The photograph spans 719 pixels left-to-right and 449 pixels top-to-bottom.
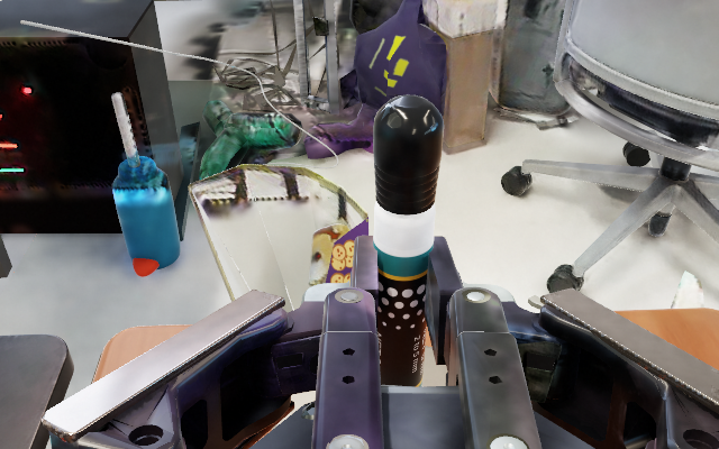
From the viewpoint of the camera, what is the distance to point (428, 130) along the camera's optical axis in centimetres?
17.3

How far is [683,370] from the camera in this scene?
5.46 inches

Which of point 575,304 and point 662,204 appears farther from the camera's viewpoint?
point 662,204

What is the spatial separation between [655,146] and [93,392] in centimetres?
135.2

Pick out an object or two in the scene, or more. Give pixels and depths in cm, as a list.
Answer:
- blue container (144, 235): 158.8 cm
- chair (669, 88): 125.9 cm

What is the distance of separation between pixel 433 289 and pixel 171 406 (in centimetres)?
8.0

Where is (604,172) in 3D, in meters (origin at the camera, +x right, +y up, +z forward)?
(0.587, 0.125, 1.725)

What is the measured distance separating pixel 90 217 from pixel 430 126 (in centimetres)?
170.2

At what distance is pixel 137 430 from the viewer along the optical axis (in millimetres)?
129

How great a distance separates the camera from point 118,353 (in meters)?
0.380

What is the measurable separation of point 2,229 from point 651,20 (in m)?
1.514

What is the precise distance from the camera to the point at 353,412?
0.123m

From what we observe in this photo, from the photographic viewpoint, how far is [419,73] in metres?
1.989

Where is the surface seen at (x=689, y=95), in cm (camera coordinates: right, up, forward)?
(56.8, 22.2, 124.2)

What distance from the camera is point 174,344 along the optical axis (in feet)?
0.483

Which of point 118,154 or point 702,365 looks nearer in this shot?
point 702,365

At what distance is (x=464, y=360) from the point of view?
13.8 centimetres

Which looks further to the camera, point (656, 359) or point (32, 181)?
point (32, 181)
